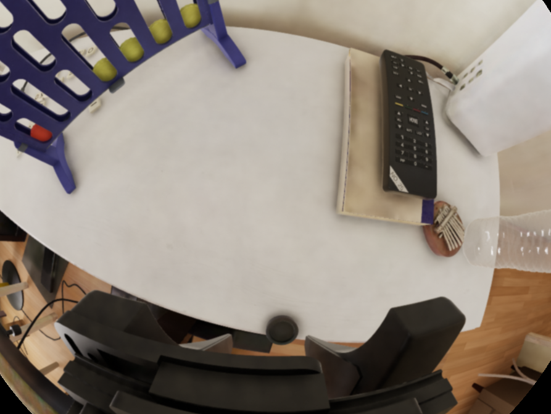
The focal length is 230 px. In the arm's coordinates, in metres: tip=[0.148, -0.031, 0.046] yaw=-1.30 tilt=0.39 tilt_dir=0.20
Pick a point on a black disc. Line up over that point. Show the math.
Black disc: at (284, 324)
Spot straight below the gripper: (267, 307)
Error right in the image: about 0.016 m
Error up in the image: about -0.017 m
Image right, in the arm's axes = (cos(yaw), sin(yaw)) = (cos(-1.30), sin(-1.30)) = (0.267, -0.964)
Image up, in the arm's axes = (-sin(yaw), cos(yaw)) = (0.964, 0.267)
Move = error right * image right + error up * image up = 0.016 * (0.267, -0.964) + (-0.017) * (0.964, 0.267) = (-0.012, -0.020) m
Goal = tip + move = (0.148, -0.031) + (-0.012, -0.020) = (0.136, -0.051) m
Length of the move = sqrt((-0.012)^2 + (-0.020)^2) = 0.023 m
Lined up to begin with (within 0.02 m)? 0.023 >= 0.02, so no
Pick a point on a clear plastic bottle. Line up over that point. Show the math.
Clear plastic bottle: at (520, 233)
Spot straight below the gripper: (267, 307)
Error right in the image: about 0.246 m
Error up in the image: about 0.059 m
Image right, in the arm's axes = (cos(yaw), sin(yaw)) = (cos(-1.30), sin(-1.30)) = (0.267, -0.964)
Image up, in the arm's axes = (-sin(yaw), cos(yaw)) = (0.964, 0.267)
Move = error right * image right + error up * image up = 0.246 * (0.267, -0.964) + 0.059 * (0.964, 0.267) = (0.123, -0.221) m
Goal = tip + move = (0.148, -0.031) + (0.123, -0.221) = (0.271, -0.252) m
Length of the move = sqrt(0.123^2 + (-0.221)^2) = 0.253 m
Lined up to begin with (within 0.02 m)? 0.253 >= 0.02, so no
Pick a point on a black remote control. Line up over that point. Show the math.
Black remote control: at (406, 74)
Spot straight below the gripper: (267, 307)
Error right in the image: about 0.142 m
Error up in the image: about 0.232 m
Image right, in the arm's axes = (cos(yaw), sin(yaw)) = (cos(-1.30), sin(-1.30)) = (0.267, -0.964)
Image up, in the arm's axes = (-sin(yaw), cos(yaw)) = (0.964, 0.267)
Move = error right * image right + error up * image up = 0.142 * (0.267, -0.964) + 0.232 * (0.964, 0.267) = (0.262, -0.075) m
Goal = tip + move = (0.148, -0.031) + (0.262, -0.075) = (0.410, -0.106) m
Length of the move = sqrt(0.262^2 + (-0.075)^2) = 0.273 m
Lined up to begin with (within 0.02 m)? 0.273 >= 0.02, so no
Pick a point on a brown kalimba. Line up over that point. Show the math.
Brown kalimba: at (447, 241)
Spot straight below the gripper: (267, 307)
Error right in the image: about 0.192 m
Error up in the image: about 0.058 m
Image right, in the arm's axes = (cos(yaw), sin(yaw)) = (cos(-1.30), sin(-1.30)) = (0.267, -0.964)
Image up, in the arm's axes = (-sin(yaw), cos(yaw)) = (0.964, 0.267)
Move = error right * image right + error up * image up = 0.192 * (0.267, -0.964) + 0.058 * (0.964, 0.267) = (0.107, -0.170) m
Goal = tip + move = (0.148, -0.031) + (0.107, -0.170) = (0.255, -0.201) m
Length of the move = sqrt(0.107^2 + (-0.170)^2) = 0.201 m
Lined up to begin with (within 0.02 m)? 0.201 >= 0.02, so no
